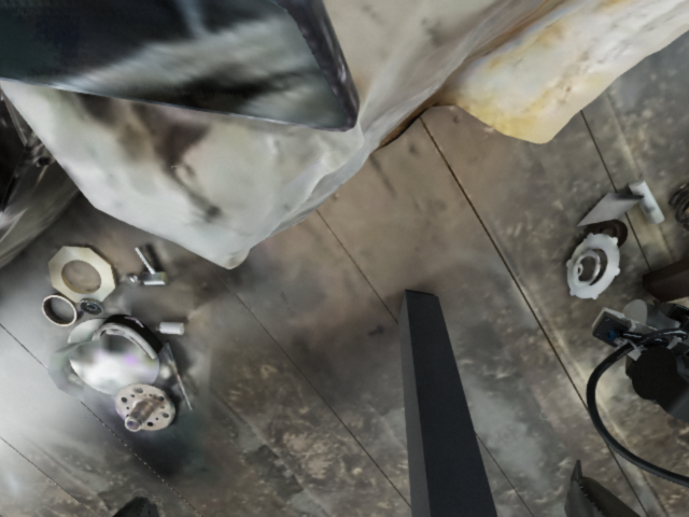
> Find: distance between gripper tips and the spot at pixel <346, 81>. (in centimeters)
approx. 10.9 centimeters
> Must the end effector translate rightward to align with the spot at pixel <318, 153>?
no
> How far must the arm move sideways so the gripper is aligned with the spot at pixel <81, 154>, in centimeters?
left by 10.8 centimeters
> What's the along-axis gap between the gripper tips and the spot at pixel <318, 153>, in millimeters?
approx. 98 millimeters
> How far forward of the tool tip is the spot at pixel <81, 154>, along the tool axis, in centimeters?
approx. 10.3 centimeters
